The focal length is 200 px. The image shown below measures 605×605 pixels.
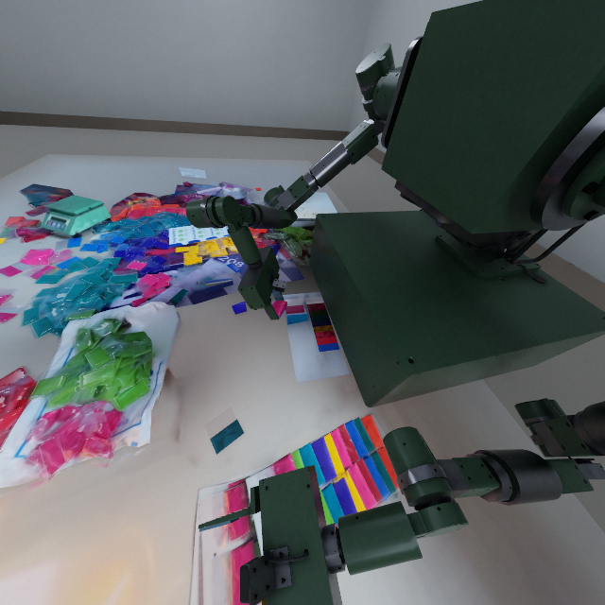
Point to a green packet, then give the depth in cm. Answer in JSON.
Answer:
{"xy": [122, 402], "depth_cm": 45.3}

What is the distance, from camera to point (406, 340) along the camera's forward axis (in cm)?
34.3

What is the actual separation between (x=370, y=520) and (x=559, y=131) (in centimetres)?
45.1

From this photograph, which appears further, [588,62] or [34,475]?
[34,475]

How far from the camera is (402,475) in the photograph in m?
0.25

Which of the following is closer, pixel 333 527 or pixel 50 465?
pixel 333 527

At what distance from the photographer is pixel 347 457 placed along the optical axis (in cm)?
40.9

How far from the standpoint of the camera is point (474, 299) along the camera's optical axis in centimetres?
42.5

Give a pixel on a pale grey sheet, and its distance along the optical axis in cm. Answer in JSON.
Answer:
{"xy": [306, 338], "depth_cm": 61.1}

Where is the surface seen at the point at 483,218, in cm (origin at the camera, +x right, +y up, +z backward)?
(23.6, 10.9, -26.5)

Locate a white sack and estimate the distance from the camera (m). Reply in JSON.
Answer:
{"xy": [138, 416], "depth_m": 0.427}

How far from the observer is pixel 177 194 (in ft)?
3.77

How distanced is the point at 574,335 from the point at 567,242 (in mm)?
821

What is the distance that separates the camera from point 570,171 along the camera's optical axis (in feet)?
0.63

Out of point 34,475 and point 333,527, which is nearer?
point 333,527

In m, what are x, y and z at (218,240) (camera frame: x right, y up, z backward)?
(-0.359, 0.266, -0.871)

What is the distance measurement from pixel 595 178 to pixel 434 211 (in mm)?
161

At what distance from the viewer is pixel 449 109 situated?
29.0cm

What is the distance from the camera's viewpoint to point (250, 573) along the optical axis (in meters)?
0.20

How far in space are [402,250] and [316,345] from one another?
1.137 feet
